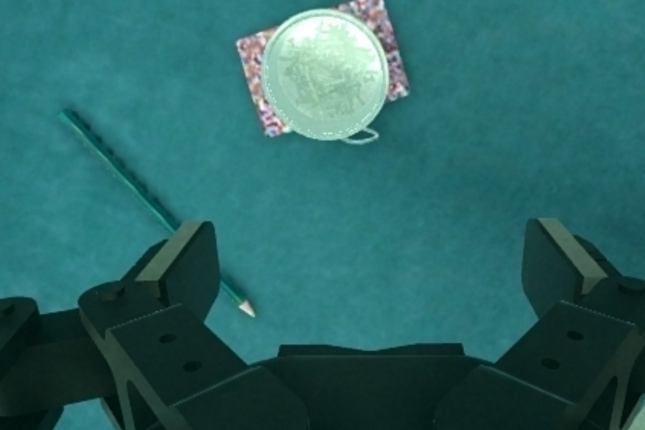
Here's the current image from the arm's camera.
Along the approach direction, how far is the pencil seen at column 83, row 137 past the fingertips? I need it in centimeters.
16.5

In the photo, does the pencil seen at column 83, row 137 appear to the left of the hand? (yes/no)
Yes

